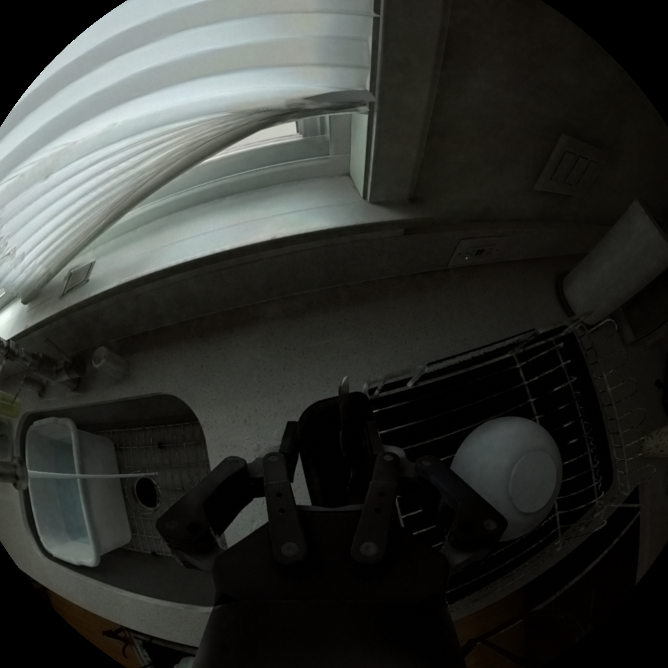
### Less than 30 inches from the camera: is that where the spot at pixel (287,369) is?
Yes.

### Using depth, how far is the metal sink grid @ (156,553) from the spot at pixel (112,310) in inches? Round it. Use a full sentence.
In the real scene, the metal sink grid @ (156,553) and the spot at pixel (112,310) are separated by 24 inches, point to point.

### I'd like to know how much farther the metal sink grid @ (156,553) is than the paper towel roll @ (606,274) from where the camera is. Measure in inches. Round it. Use a full sentence.
The difference in camera distance, the metal sink grid @ (156,553) minus the paper towel roll @ (606,274), is 4 inches.

### what is distance of the tap lever @ (76,362) to the camera
Measure in inches. Round it. Use a full sentence.
From the lens, the tap lever @ (76,362) is about 14 inches away.

### From where this photo was taken, how far away is the black dish rack @ (535,365) in inches? Round it. Use a full sentence.
The camera sees the black dish rack @ (535,365) at a depth of 14 inches.

### 10 inches — is the spot at pixel (185,455) closer than that to the camera?
No.

